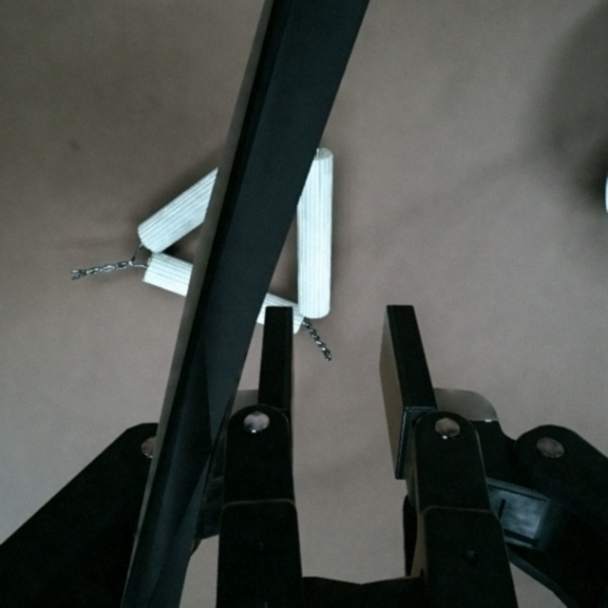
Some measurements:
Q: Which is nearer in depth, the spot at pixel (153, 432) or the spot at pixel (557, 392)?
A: When the spot at pixel (153, 432) and the spot at pixel (557, 392) are compared by distance to the camera, the closer is the spot at pixel (153, 432).
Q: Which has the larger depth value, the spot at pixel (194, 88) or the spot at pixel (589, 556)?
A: As for the spot at pixel (194, 88) and the spot at pixel (589, 556), the farther away is the spot at pixel (194, 88).
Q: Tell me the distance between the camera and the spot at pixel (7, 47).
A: From where the picture was taken, the spot at pixel (7, 47) is about 17.4 centimeters away.
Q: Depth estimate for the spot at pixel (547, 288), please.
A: The camera sees the spot at pixel (547, 288) at a depth of 21.7 centimeters.
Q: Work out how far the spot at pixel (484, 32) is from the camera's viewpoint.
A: Relative to the camera, the spot at pixel (484, 32) sits at a depth of 17.1 centimeters.
